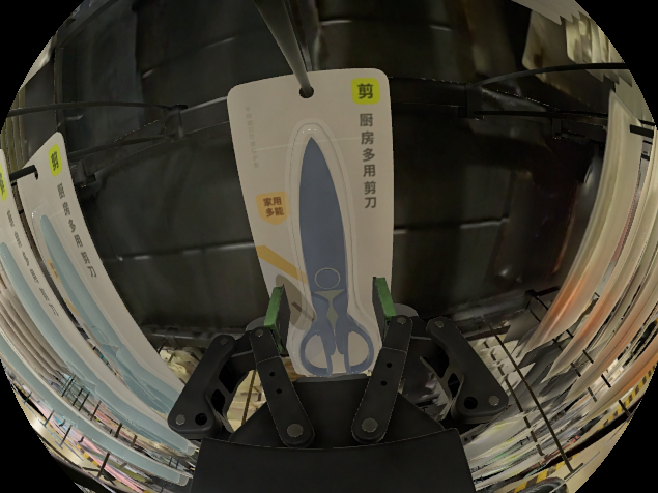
Question: Is the light blue scissors packet at (154, 427) farther from the camera than the spot at (380, 483)?
1. Yes
2. No
Answer: 1

Question: Give me the range from the camera to the hanging card packets at (590, 255).
1. 14.4 cm
2. 8.1 cm
Answer: 2

Question: From the camera, how far is the spot at (309, 345)?
1. 21.1 cm
2. 6.0 cm
3. 11.3 cm
4. 3.2 cm
Answer: 1

Question: Does the gap between the lens and the spot at (238, 106) exceed 30 cm?
1. No
2. Yes
Answer: 1

Question: Tell me the distance from the viewpoint to the spot at (254, 419).
1. 23.3 cm
2. 13.0 cm
3. 7.3 cm
Answer: 3

Question: Estimate depth: the spot at (232, 96).
1. 11.4 cm
2. 18.6 cm
3. 30.4 cm
4. 6.9 cm
Answer: 1

Question: Please tell me whether the spot at (282, 198) or the spot at (379, 97) is farther from the camera.
1. the spot at (379, 97)
2. the spot at (282, 198)
Answer: 2

